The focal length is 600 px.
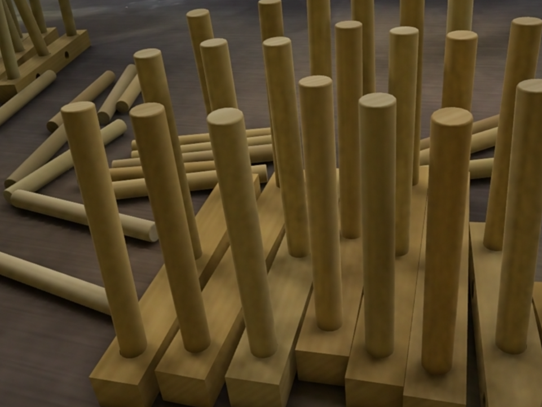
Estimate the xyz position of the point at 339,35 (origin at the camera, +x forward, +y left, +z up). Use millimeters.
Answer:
(203, -23, 57)

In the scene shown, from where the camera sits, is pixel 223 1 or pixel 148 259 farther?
pixel 223 1

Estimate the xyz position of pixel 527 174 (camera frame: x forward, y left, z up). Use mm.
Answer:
(154, -66, 8)

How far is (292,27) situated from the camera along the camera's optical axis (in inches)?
21.78

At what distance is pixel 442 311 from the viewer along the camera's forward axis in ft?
0.547

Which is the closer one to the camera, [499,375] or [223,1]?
[499,375]

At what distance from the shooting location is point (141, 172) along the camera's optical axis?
1.070 feet

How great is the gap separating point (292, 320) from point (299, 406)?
2.9 cm

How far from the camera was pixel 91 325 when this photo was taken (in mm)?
239

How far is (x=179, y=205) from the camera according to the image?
0.171m

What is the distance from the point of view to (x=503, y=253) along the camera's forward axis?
172 millimetres

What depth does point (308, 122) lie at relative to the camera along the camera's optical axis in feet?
0.542

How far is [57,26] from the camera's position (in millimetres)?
643

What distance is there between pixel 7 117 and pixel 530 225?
0.374 m

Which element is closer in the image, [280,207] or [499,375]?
[499,375]

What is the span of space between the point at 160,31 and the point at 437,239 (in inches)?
19.40

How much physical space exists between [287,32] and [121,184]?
0.939 ft
